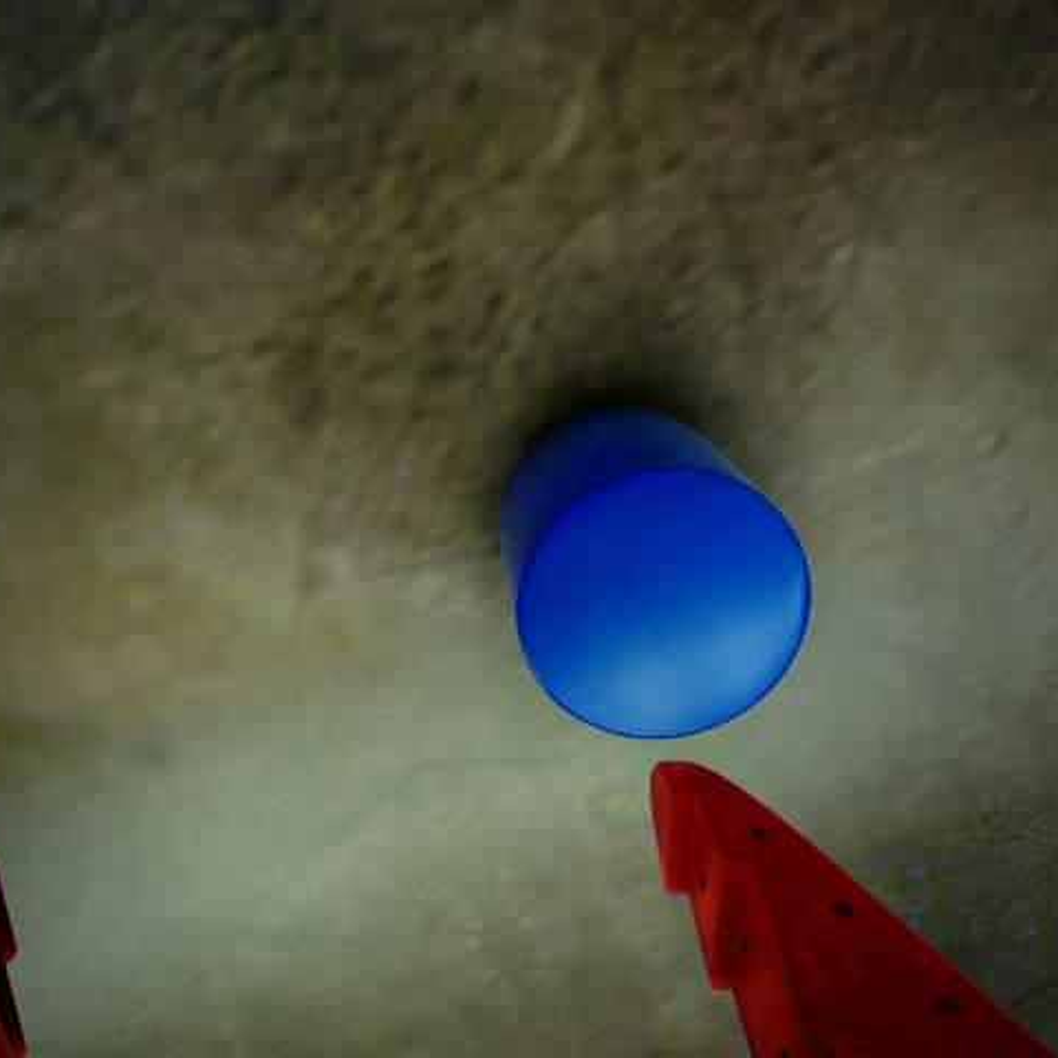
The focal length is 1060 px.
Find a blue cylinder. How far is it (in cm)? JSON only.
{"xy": [664, 587], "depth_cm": 13.0}
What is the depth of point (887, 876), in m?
0.186
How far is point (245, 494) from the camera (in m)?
0.160
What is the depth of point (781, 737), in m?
0.177
